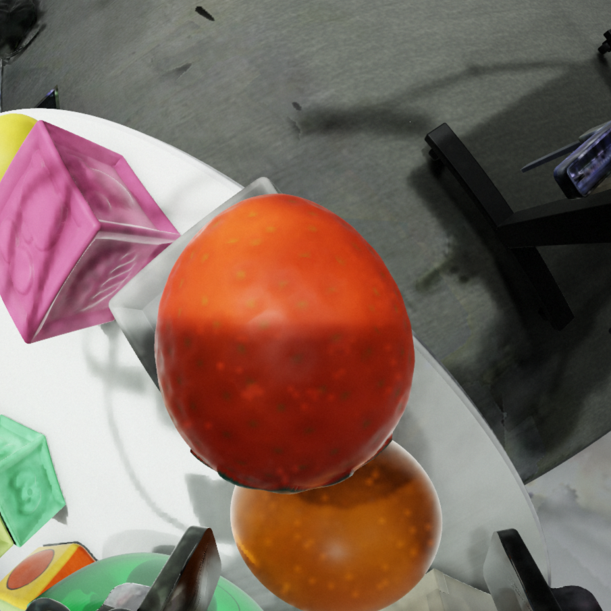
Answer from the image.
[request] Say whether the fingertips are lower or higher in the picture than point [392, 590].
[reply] The fingertips are higher in the picture.
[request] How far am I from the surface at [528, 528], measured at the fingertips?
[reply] 11.8 cm.
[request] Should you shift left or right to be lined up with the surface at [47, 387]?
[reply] The answer is left.
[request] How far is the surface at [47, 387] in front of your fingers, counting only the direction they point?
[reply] Something like 4.1 cm.
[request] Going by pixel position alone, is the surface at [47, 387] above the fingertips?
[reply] Yes.
